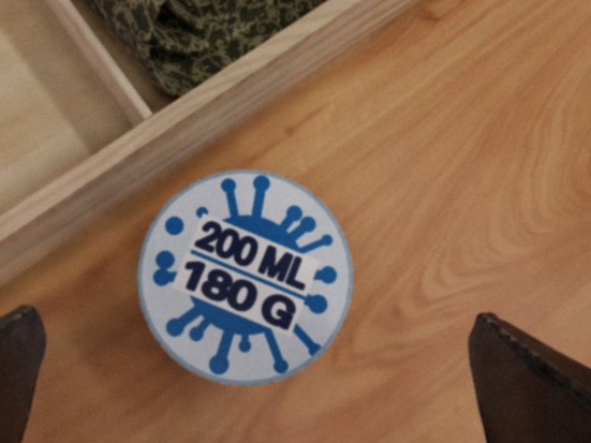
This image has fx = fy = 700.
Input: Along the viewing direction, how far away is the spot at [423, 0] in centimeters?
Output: About 29.3 cm
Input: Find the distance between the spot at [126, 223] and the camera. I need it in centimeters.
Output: About 26.2 cm
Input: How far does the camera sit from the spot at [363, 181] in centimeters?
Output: About 27.6 cm
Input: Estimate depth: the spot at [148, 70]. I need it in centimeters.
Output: About 22.8 cm
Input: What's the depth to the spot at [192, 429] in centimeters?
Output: About 25.3 cm
